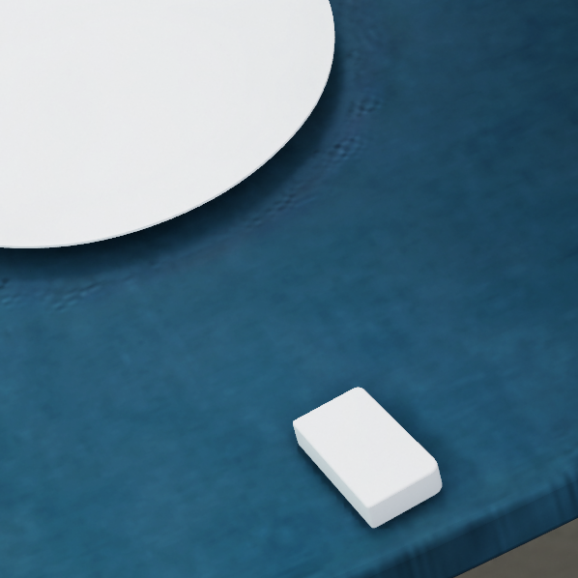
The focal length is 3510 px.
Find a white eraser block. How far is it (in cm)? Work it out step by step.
Position in the image: (377, 467)
Edge pixels: (334, 484), (401, 426)
Size in the image = √((401 − 334)² + (484 − 426)²) = 89 px
Real size ≈ 3.2 cm
Depth = focal length × real size ÷ size in the image = 3510 × 3.2 ÷ 89 = 126.2 cm
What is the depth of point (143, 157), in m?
1.414
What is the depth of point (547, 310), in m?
1.316
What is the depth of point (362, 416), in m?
1.273
